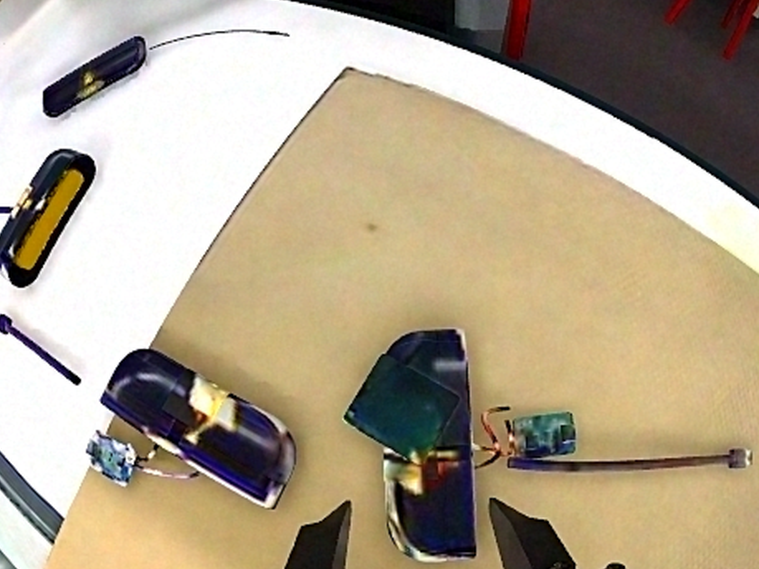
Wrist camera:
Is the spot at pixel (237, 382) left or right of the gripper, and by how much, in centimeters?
Approximately 8.5 cm left.
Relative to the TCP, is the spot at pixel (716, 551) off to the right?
Yes
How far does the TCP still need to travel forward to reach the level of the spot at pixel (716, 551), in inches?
About 0.5 in along the axis.
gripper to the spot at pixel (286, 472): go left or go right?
From what I can see, left.
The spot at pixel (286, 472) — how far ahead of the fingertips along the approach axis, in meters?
0.018 m in the pointing direction.
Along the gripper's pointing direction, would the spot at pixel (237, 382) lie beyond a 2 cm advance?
Yes
